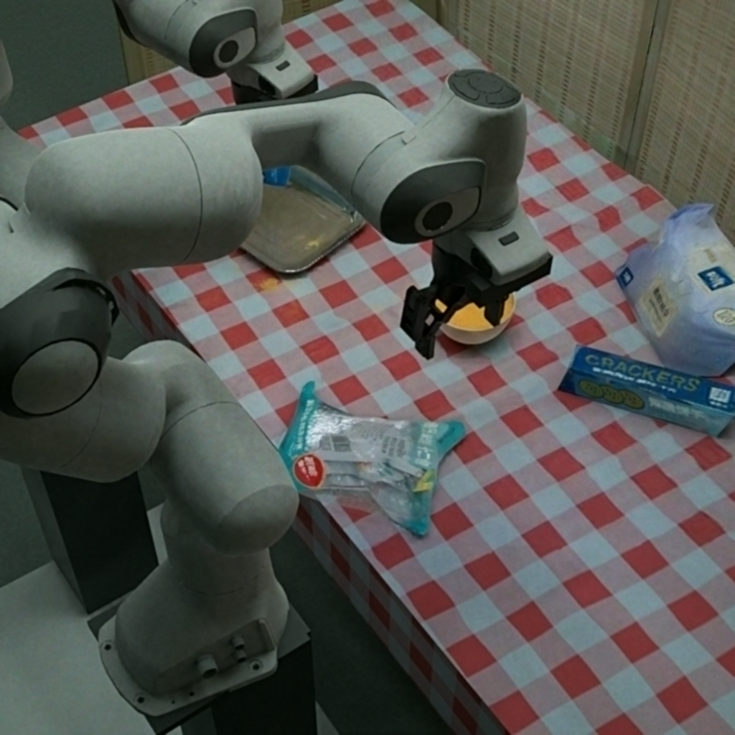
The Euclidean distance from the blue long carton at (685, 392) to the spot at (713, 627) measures 1.1 ft.
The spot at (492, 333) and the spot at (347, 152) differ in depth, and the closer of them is the spot at (347, 152).
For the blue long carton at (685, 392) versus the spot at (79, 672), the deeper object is the spot at (79, 672).
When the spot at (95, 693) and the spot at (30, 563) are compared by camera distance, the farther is the spot at (30, 563).
